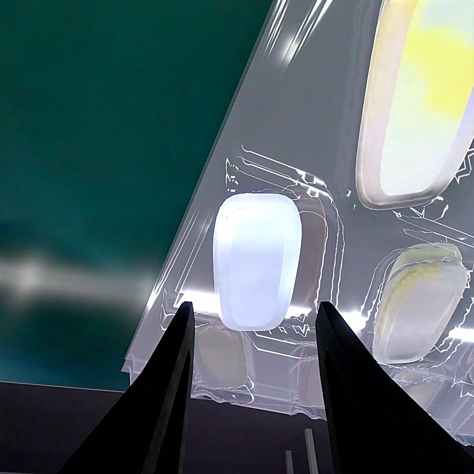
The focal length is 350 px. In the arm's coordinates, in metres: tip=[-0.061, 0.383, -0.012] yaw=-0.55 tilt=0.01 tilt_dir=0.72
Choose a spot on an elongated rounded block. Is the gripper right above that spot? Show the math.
Elongated rounded block: at (409, 338)
Spot straight below the gripper: (254, 288)
Gap right in the picture ≈ 0.068 m
Gap up in the picture ≈ -0.035 m
Picture right, in the arm's axes = (cos(yaw), sin(yaw)) = (cos(-0.55), sin(-0.55)) = (0.853, -0.523)
Picture up, in the arm's axes = (-sin(yaw), cos(yaw)) = (0.523, 0.853)
Move = gap right · picture right + gap up · picture up = 0.068 · (0.853, -0.523) + (-0.035) · (0.523, 0.853) = (0.040, -0.065) m
Target = tip + move = (-0.061, 0.383) + (0.040, -0.065) = (-0.021, 0.318) m
Length of the move = √(0.040² + (-0.065)²) = 0.076 m
Lined up (within 0.02 m)? 0.076 ≥ 0.02, so no
